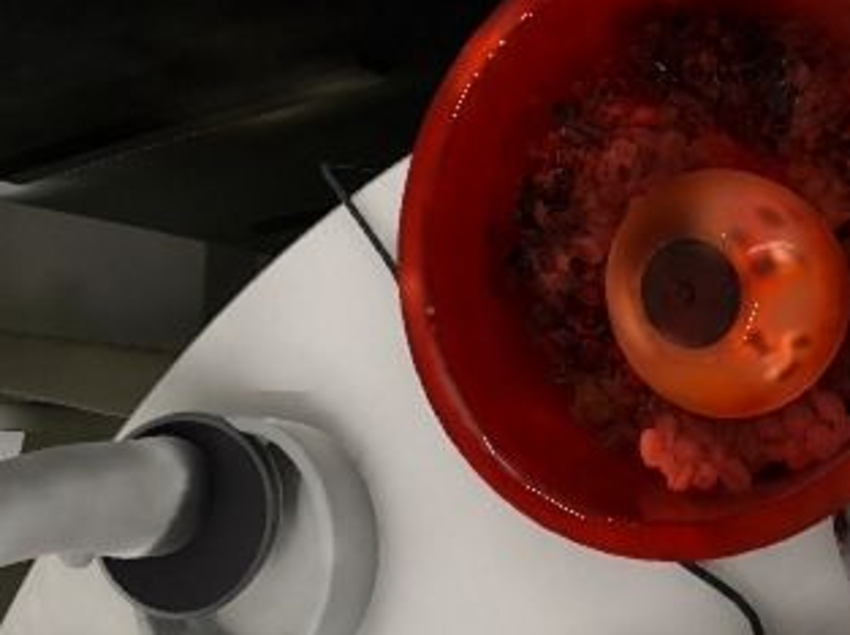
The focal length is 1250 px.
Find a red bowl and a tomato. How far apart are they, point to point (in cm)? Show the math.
Red bowl: at (435, 275), depth: about 35.5 cm
Tomato: at (740, 280), depth: about 29.3 cm
Gap across the image: about 7.4 cm
Depth gap = 35.5 - 29.3 = 6.2 cm
Straight-line distance = sqrt(gap across the image^2 + depth gap^2) = sqrt(7.4^2 + 6.2^2) = 9.7 cm
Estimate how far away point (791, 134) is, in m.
0.327
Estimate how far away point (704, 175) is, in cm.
31.2
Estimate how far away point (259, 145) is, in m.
1.009
